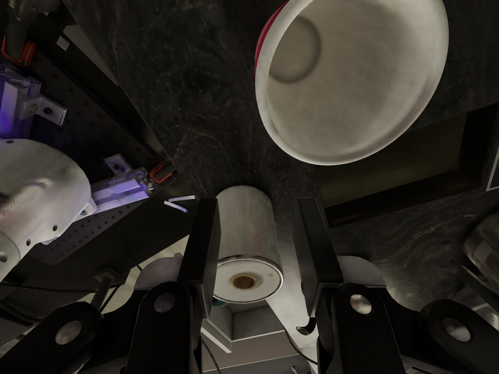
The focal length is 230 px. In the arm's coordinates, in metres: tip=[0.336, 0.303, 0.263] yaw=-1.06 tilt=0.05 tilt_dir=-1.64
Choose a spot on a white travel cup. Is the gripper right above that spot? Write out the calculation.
White travel cup: at (339, 103)
Spot straight below the gripper: (244, 93)
Offset right in the picture ≈ 0.071 m
Offset up in the picture ≈ 0.015 m (as if seen from straight overhead; perspective puts the point's pixel below the landing spot)
Picture right, in the arm's axes = (cos(yaw), sin(yaw)) = (cos(-1.06), sin(-1.06)) = (0.489, -0.872)
Picture up, in the arm's axes = (-sin(yaw), cos(yaw)) = (0.872, 0.489)
Move = offset right * picture right + offset up * picture up = 0.071 * (0.489, -0.872) + 0.015 * (0.872, 0.489) = (0.048, -0.055) m
Target = tip + move = (0.336, 0.303) + (0.048, -0.055) = (0.384, 0.248) m
Length of the move = sqrt(0.048^2 + (-0.055)^2) = 0.073 m
Lined up (within 0.02 m)? 0.073 >= 0.02, so no
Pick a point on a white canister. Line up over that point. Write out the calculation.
White canister: at (256, 229)
Spot straight below the gripper: (244, 93)
Offset right in the picture ≈ 0.010 m
Offset up in the picture ≈ -0.130 m
Picture right, in the arm's axes = (cos(yaw), sin(yaw)) = (cos(-1.06), sin(-1.06)) = (0.489, -0.872)
Picture up, in the arm's axes = (-sin(yaw), cos(yaw)) = (0.872, 0.489)
Move = offset right * picture right + offset up * picture up = 0.010 * (0.489, -0.872) + (-0.130) * (0.872, 0.489) = (-0.108, -0.072) m
Target = tip + move = (0.336, 0.303) + (-0.108, -0.072) = (0.228, 0.231) m
Length of the move = sqrt((-0.108)^2 + (-0.072)^2) = 0.130 m
Lined up before moving (within 0.02 m)? 0.130 >= 0.02, so no
